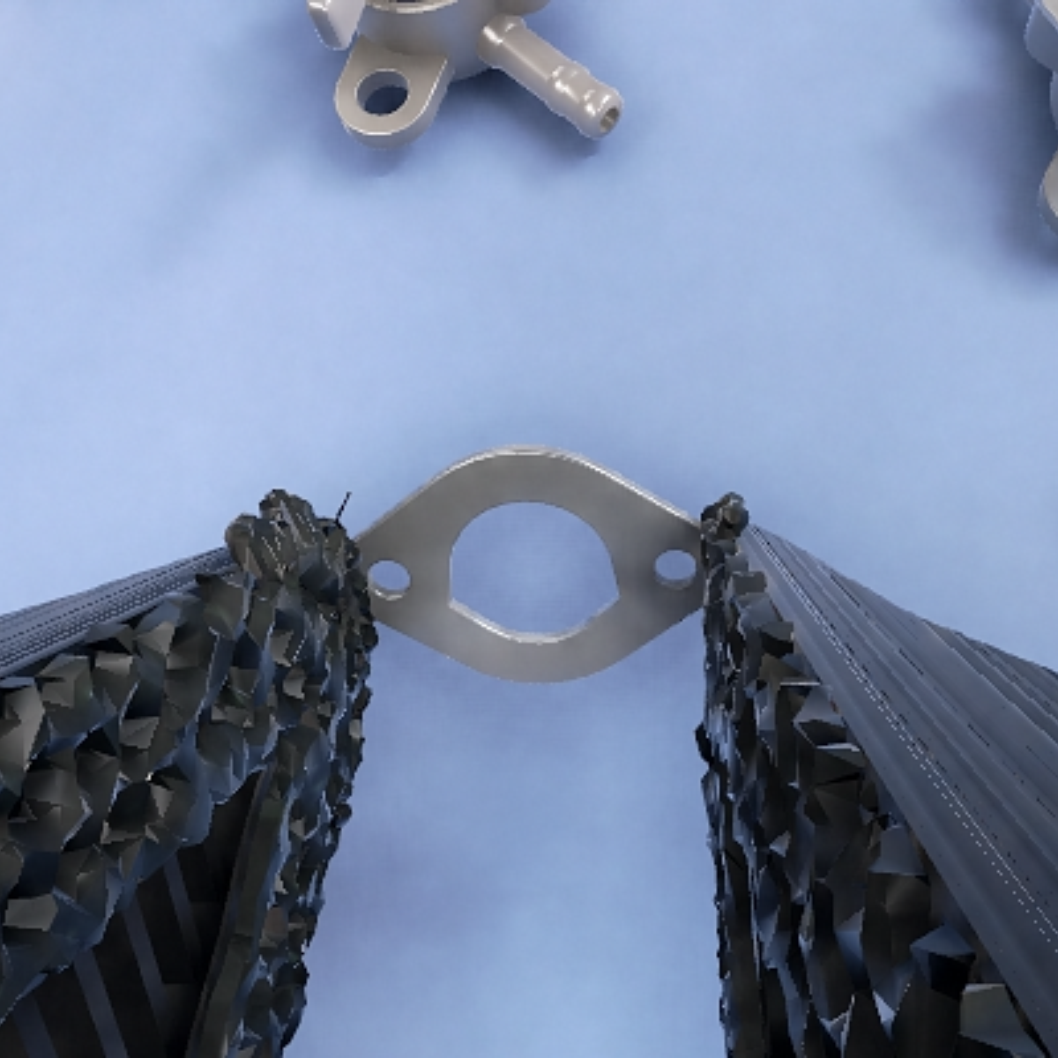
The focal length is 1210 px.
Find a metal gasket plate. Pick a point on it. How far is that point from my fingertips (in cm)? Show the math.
Where the fingertips would meet: at (531, 592), depth ≈ 9.7 cm
Metal gasket plate: at (416, 614), depth ≈ 9.7 cm
Forward = object depth - fingertip depth = 9.7 - 9.7 = 0.0 cm
Right of the fingertips ≈ -0.9 cm
Down from the fingertips ≈ 0.2 cm
Total distance = √(forward² + right² + down²) = √(0.0² + (-0.9)² + 0.2²) = 0.9 cm
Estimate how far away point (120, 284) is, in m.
0.140
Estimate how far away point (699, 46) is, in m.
0.145
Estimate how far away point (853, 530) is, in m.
0.127
